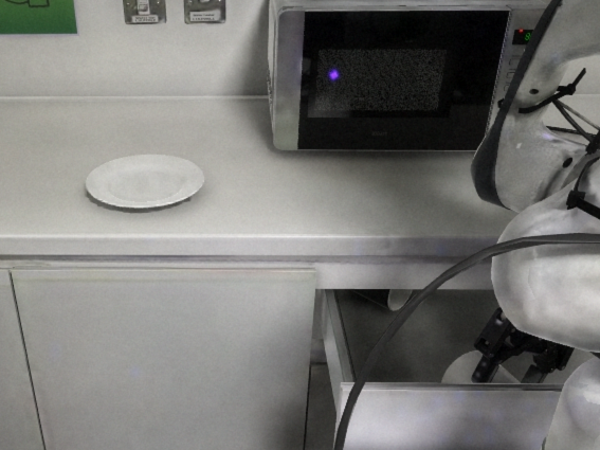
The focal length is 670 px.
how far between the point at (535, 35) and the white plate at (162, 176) 608 millimeters
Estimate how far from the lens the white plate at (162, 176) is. 1080 millimeters
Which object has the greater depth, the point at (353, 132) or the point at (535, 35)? the point at (353, 132)
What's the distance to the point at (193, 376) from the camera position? 1066 millimeters
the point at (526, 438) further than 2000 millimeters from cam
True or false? false
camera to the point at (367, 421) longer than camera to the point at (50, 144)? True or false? false
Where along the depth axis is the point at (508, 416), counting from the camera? 815 millimeters
